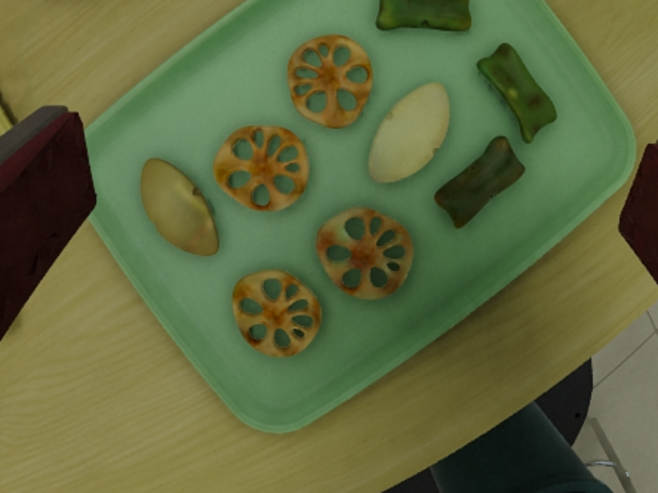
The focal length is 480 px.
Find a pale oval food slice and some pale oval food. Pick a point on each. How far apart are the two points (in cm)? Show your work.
Pale oval food slice: pixel (421, 110), depth ≈ 26.1 cm
Pale oval food: pixel (171, 203), depth ≈ 26.2 cm
Difference in the image plane ≈ 14.9 cm
Depth difference = 26.2 - 26.1 = 0.1 cm
Straight-line distance = √(difference in the image plane² + depth difference²) = √(14.9² + 0.1²) = 14.9 cm
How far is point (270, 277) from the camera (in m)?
0.266
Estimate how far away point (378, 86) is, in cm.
27.3
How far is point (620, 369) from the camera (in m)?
1.004
